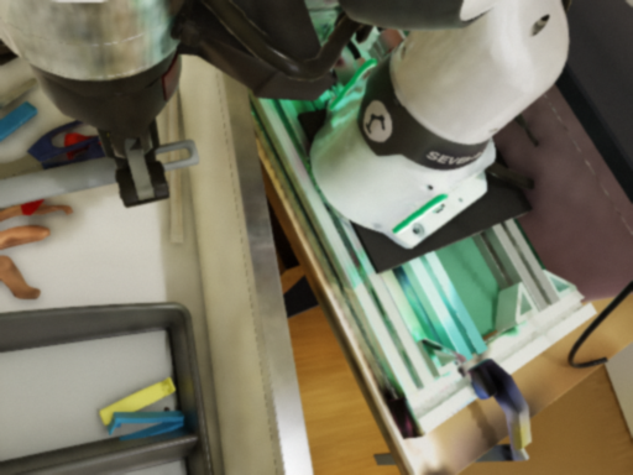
How far away from the viewer does the blue clip at column 177, row 419 sit?
It's 42.9 centimeters away.
How far away from the viewer does the beige strip at column 173, row 186 sit?
It's 53.0 centimeters away.
How far away from the viewer does the grey spatula at column 50, row 179 sit?
It's 37.0 centimeters away.
